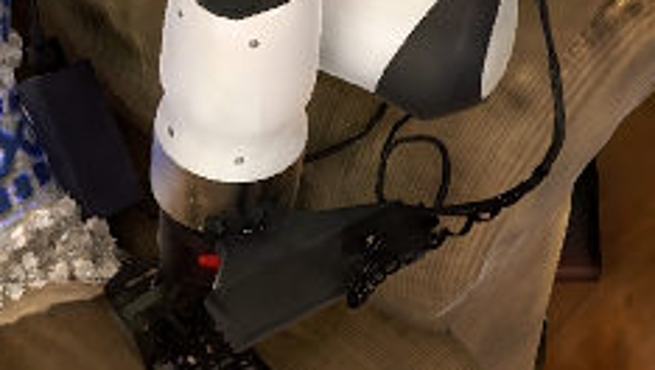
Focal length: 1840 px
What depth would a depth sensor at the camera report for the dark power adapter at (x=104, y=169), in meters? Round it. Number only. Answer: 1.3
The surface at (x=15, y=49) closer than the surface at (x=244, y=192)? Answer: No
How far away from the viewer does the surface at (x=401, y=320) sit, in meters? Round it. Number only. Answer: 1.3
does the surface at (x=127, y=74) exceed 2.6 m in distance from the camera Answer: No
